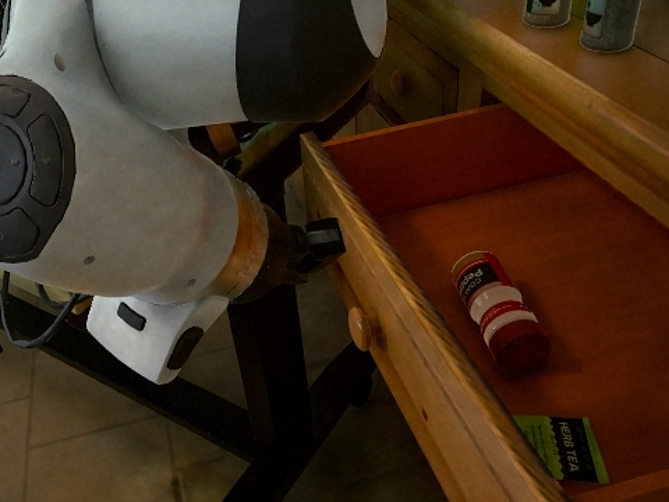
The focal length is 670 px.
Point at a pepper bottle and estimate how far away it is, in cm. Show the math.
Pixel: (501, 318)
Endpoints: (463, 256), (533, 368)
Apparent size = √((533 − 463)² + (368 − 256)²) = 132 px
True size ≈ 13.5 cm
Depth = focal length × true size / apparent size = 670 × 13.5 / 132 = 68.5 cm
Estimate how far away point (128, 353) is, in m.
0.394
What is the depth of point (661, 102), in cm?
52.1
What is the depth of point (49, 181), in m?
0.244
